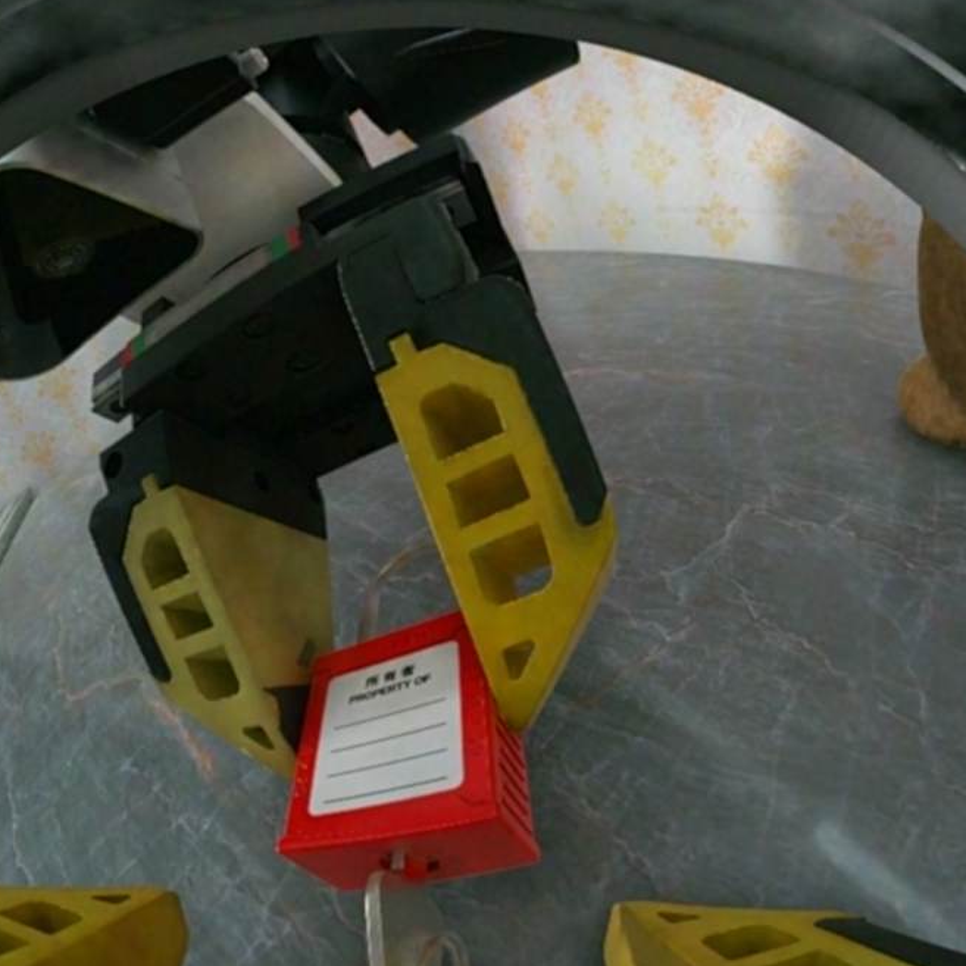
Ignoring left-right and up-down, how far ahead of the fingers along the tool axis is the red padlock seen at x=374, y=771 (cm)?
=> roughly 0.8 centimeters
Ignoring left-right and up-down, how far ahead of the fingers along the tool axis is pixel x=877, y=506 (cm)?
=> roughly 7.3 centimeters
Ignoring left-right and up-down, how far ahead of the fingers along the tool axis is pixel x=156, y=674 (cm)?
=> roughly 2.4 centimeters
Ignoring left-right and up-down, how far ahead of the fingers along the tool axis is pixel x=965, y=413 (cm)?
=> roughly 6.1 centimeters
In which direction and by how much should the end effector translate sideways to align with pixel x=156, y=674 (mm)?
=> 48 millimeters to the left
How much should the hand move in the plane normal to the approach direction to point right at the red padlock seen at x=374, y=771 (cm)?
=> 0.3 centimeters to the left, 2.9 centimeters up
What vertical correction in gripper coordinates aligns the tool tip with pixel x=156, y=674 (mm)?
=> 38 millimeters up
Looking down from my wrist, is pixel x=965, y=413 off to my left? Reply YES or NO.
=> NO
